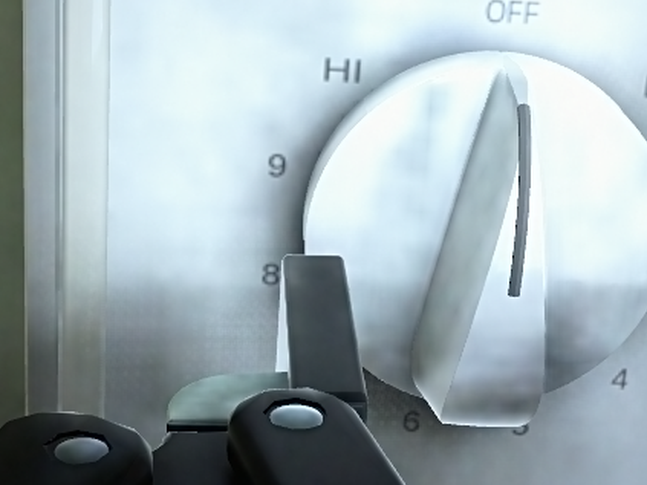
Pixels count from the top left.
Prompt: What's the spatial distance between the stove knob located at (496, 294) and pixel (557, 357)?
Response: 1.1 inches.

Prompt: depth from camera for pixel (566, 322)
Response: 7.6 inches.

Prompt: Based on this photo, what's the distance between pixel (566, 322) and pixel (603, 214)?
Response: 0.6 inches.

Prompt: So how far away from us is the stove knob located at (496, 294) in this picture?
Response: 6.8 inches.

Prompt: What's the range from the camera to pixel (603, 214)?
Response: 7.3 inches.

